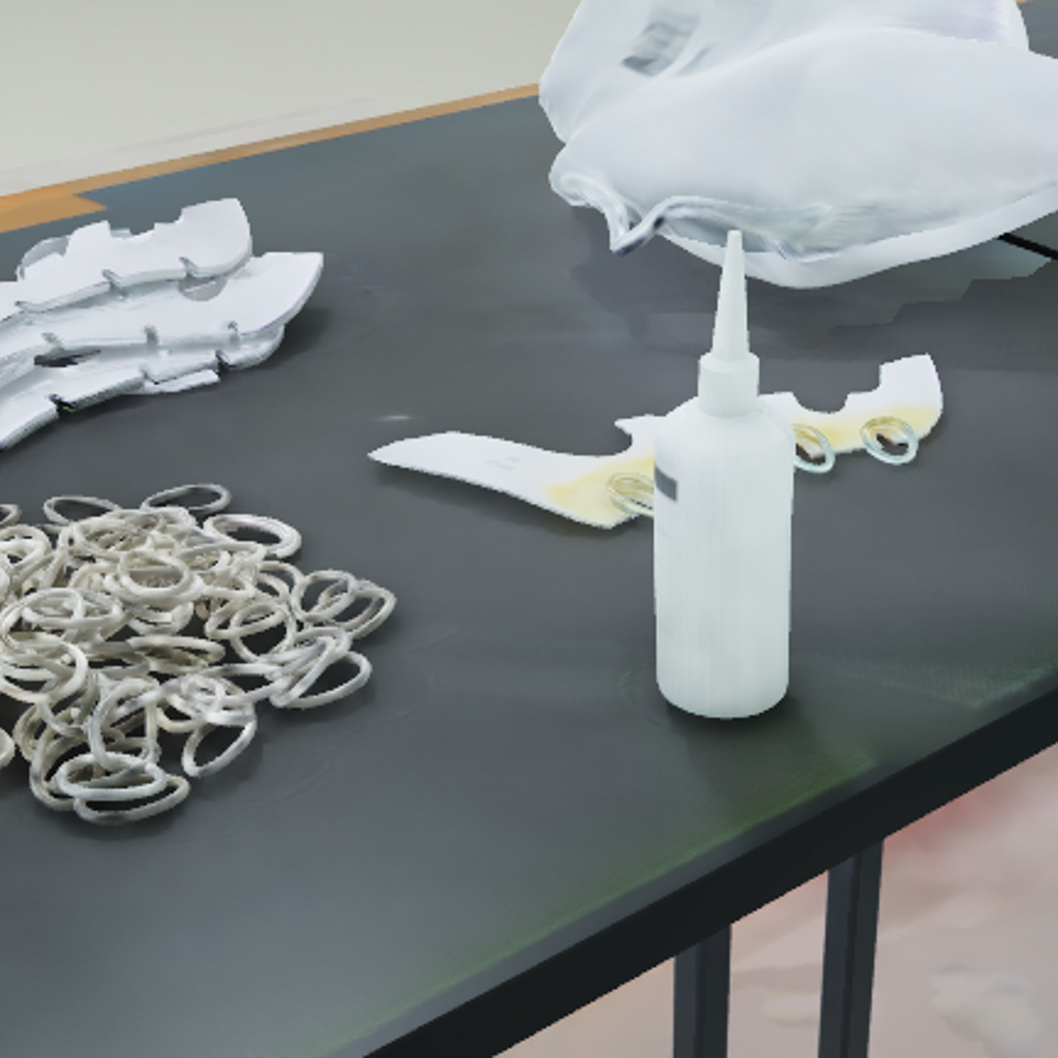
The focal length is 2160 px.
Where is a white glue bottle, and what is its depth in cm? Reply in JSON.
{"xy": [713, 620], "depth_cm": 61.2}
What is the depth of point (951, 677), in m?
0.659
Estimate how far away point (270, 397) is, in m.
0.821
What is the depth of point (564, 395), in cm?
83.2
